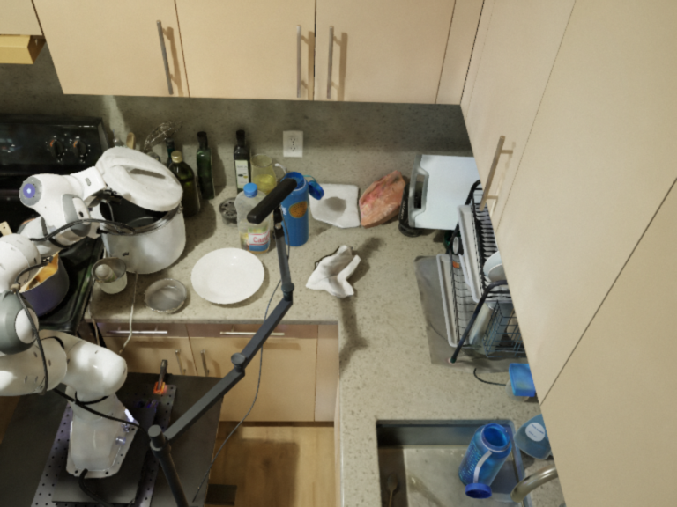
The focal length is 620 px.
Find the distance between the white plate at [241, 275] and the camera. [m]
2.04 m
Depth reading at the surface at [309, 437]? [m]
2.58 m
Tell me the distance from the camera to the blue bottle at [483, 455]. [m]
1.58 m
